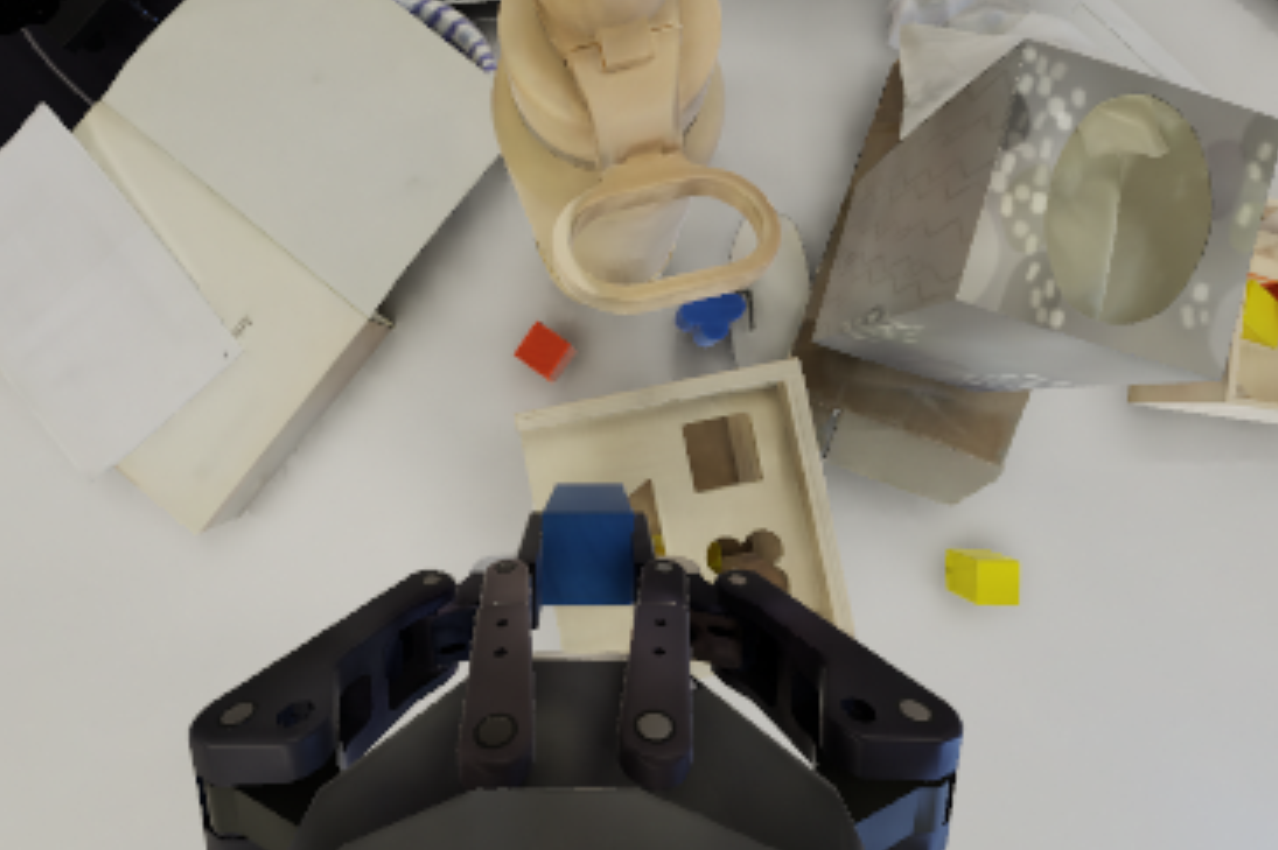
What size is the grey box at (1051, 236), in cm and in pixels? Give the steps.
Actual span ≈ 16.0 cm
Opposite edges: (1007, 391), (1102, 60)
Span in pixels = √((1102 − 1007)² + (391 − 60)²) = 344 px
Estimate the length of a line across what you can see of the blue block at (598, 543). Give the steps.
Actual span ≈ 2.8 cm
Opposite edges: (542, 543), (630, 543)
Span in pixels = 630 − 542 = 88 px
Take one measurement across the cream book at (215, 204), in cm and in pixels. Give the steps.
Actual span ≈ 24.8 cm
Opposite edges: (94, 108), (384, 339)
Span in pixels = √((384 − 94)² + (339 − 108)²) = 371 px
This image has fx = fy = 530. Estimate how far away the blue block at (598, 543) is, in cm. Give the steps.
Depth = focal length × actual span / span in pixels = 530 × 2.8 / 88 = 16.9 cm
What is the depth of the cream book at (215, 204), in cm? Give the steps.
Depth = focal length × actual span / span in pixels = 530 × 24.8 / 371 = 35.4 cm
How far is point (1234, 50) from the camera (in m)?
0.391
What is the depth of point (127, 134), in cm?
35.7
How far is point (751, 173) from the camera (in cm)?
39.3
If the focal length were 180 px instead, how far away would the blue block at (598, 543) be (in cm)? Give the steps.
Depth = focal length × actual span / span in pixels = 180 × 2.8 / 88 = 5.7 cm
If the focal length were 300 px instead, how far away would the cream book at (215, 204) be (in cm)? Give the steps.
Depth = focal length × actual span / span in pixels = 300 × 24.8 / 371 = 20.1 cm
